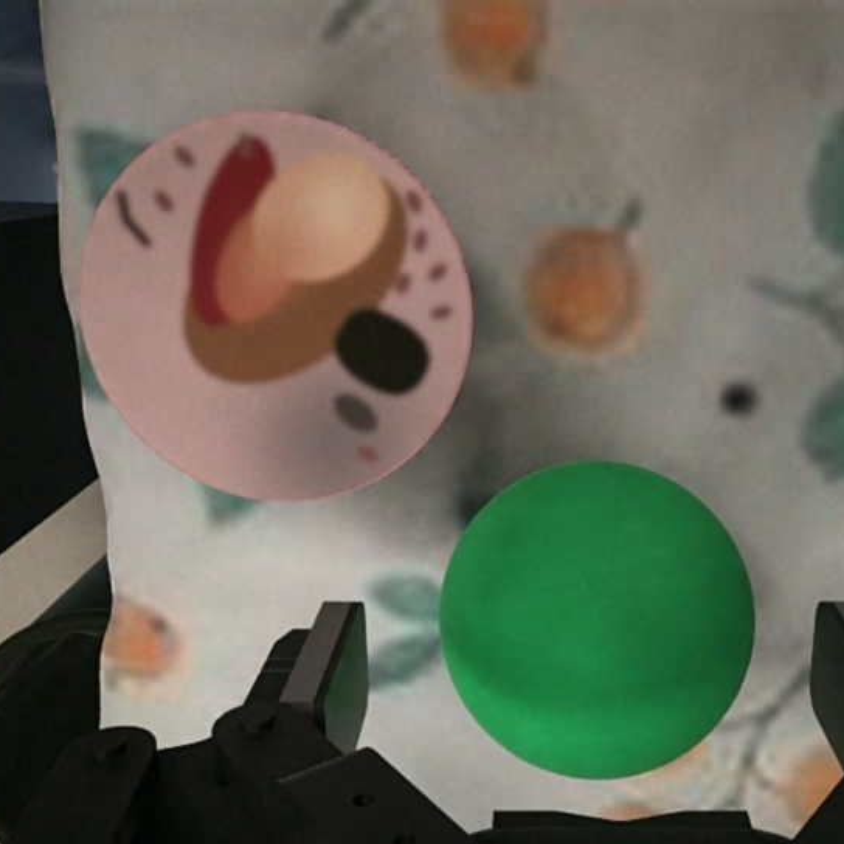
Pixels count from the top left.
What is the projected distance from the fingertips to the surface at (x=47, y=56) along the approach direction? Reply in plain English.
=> Around 39 mm to go.
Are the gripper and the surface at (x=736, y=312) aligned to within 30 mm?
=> no
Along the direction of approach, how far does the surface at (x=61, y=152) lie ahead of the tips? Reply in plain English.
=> About 39 mm.
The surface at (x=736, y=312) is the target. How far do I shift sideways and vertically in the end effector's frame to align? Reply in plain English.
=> It's 32 mm to the right and 54 mm up in the gripper's frame.
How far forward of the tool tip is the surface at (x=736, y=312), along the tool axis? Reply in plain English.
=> Looks like 38 mm.
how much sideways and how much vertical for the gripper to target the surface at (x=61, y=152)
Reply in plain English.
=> 104 mm to the left and 86 mm up.
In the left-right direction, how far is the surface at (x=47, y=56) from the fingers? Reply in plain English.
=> From here, 104 mm to the left.
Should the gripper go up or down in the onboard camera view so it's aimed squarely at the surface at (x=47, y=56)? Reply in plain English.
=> Up, in the image.
